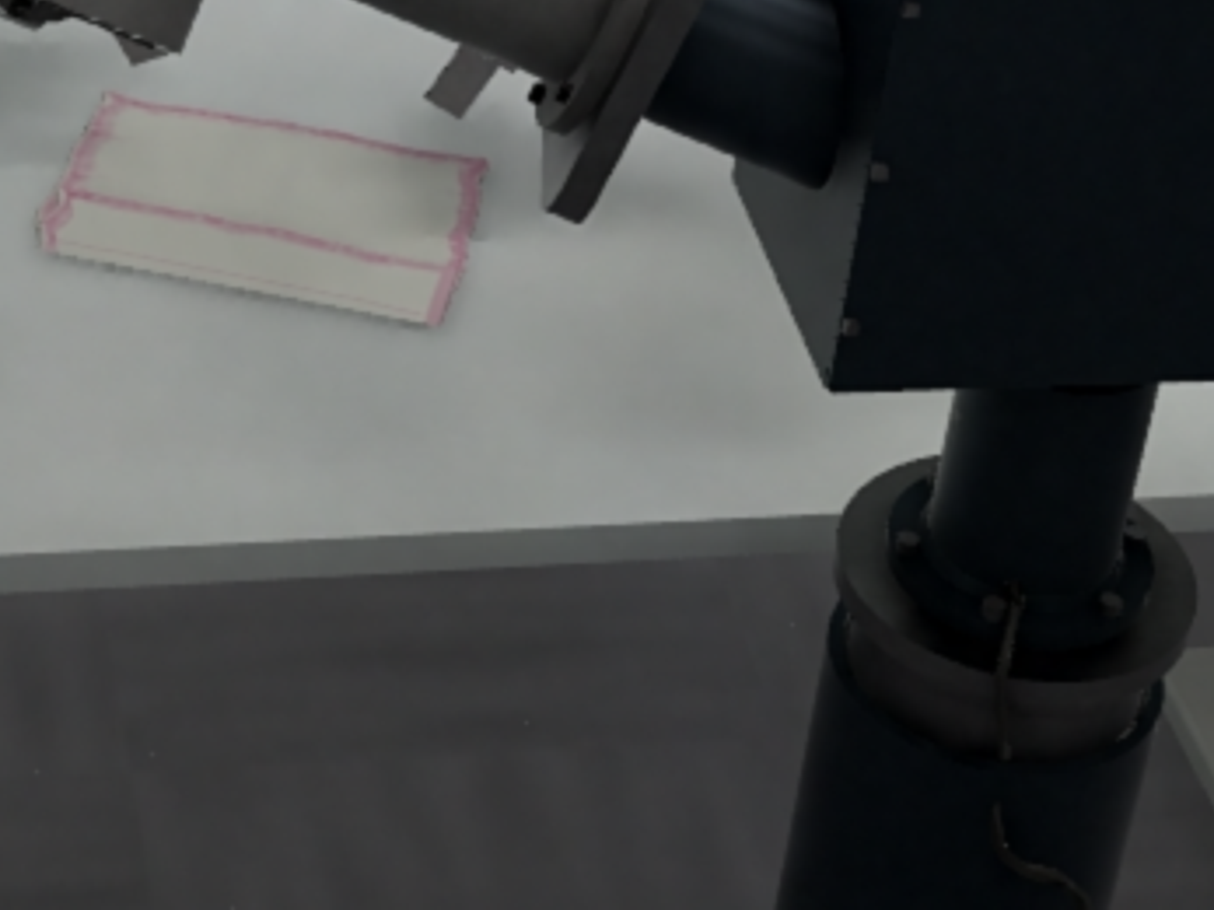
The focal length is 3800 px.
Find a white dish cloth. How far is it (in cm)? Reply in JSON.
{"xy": [197, 197], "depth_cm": 209.5}
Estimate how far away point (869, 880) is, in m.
1.720
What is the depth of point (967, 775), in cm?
166.6
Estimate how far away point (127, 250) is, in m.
2.042
